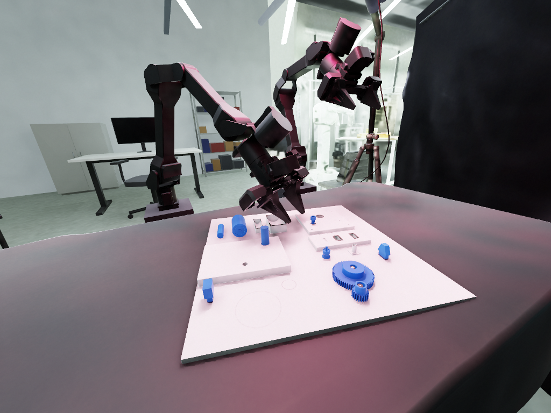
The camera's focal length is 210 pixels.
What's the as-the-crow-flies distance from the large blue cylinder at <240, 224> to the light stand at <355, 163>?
0.759 meters
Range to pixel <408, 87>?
1.542 meters
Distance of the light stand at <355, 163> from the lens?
1.012 meters
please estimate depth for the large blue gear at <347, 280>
0.312 meters
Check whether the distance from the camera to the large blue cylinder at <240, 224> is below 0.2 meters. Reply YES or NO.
NO
